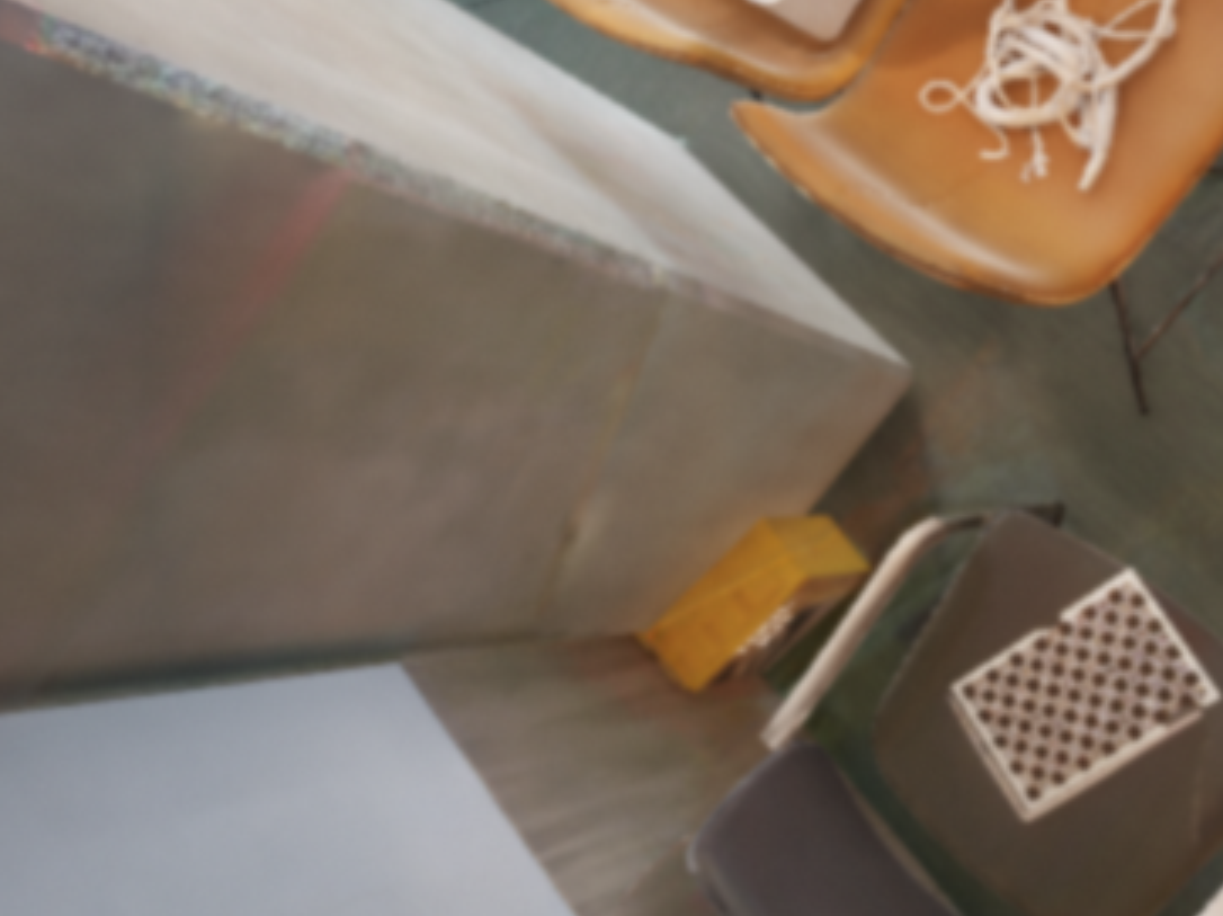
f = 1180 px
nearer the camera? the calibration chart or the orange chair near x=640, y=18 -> the orange chair
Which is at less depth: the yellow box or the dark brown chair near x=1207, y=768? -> the dark brown chair
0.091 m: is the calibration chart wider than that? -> yes
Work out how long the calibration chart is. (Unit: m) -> 0.30 m
